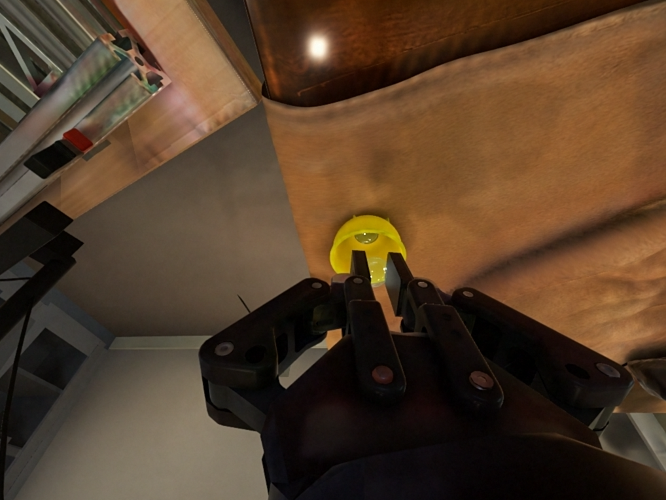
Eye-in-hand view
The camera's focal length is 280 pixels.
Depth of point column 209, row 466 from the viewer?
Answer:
about 1.40 meters
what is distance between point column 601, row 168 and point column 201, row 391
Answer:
about 1.98 meters
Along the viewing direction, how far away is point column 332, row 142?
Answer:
about 0.19 meters
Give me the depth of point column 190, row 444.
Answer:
about 1.48 meters
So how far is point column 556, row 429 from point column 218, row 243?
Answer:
about 1.39 meters
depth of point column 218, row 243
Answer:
about 1.33 meters
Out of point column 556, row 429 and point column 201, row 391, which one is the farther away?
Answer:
point column 201, row 391
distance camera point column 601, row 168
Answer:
about 0.20 meters
